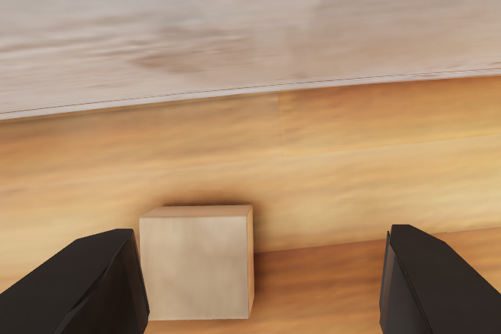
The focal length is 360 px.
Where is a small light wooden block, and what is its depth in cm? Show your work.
Pixel: (196, 256)
Edges: (195, 206), (198, 319)
Size in pixels = sqrt((198 - 195)**2 + (319 - 206)**2) = 113 px
Actual size ~ 3.1 cm
Depth = focal length * actual size / size in pixels = 360 * 3.1 / 113 = 9.9 cm
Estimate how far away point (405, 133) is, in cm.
11.2
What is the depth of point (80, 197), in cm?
11.2
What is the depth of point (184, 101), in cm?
11.1
